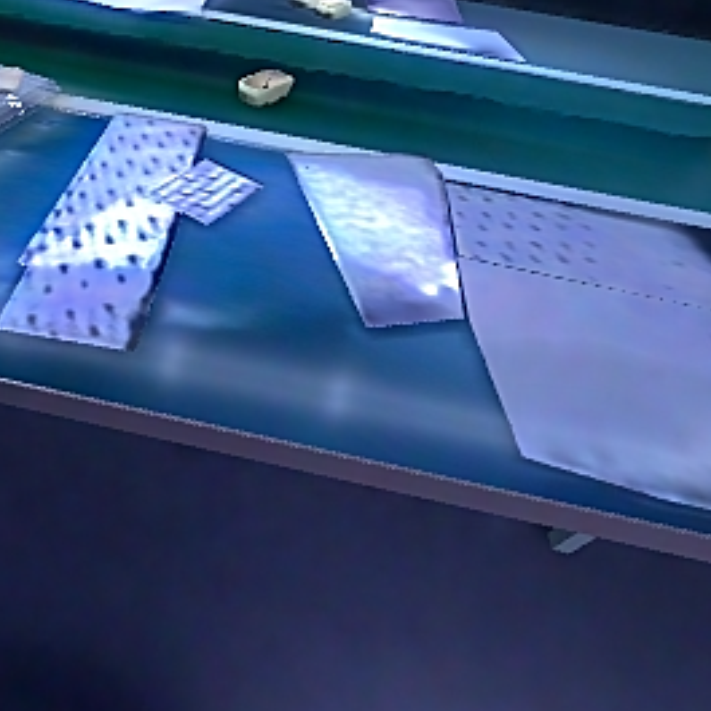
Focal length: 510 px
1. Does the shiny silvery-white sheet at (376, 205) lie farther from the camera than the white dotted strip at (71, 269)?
yep
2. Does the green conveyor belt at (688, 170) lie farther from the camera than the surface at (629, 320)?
yep
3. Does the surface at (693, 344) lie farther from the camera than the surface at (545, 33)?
nope
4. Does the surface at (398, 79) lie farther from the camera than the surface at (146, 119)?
yep
